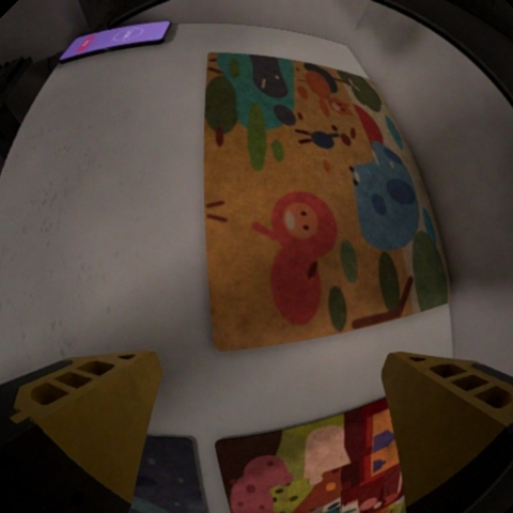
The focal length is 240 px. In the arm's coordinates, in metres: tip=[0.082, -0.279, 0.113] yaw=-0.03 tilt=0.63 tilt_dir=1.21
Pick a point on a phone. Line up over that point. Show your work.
Phone: at (137, 40)
Spot straight below the gripper: (248, 349)
Gap right in the picture ≈ -0.160 m
Gap up in the picture ≈ 0.334 m
Picture right, in the arm's axes = (cos(yaw), sin(yaw)) = (cos(-0.03), sin(-0.03)) = (1.000, -0.030)
Picture up, in the arm's axes = (-sin(yaw), cos(yaw)) = (0.030, 1.000)
Move = gap right · picture right + gap up · picture up = -0.160 · (1.000, -0.030) + 0.334 · (0.030, 1.000) = (-0.150, 0.339) m
Goal = tip + move = (0.082, -0.279) + (-0.150, 0.339) = (-0.068, 0.060) m
Length of the move = √((-0.150)² + 0.339²) = 0.371 m
Lined up already (within 0.02 m)? 0.371 ≥ 0.02, so no
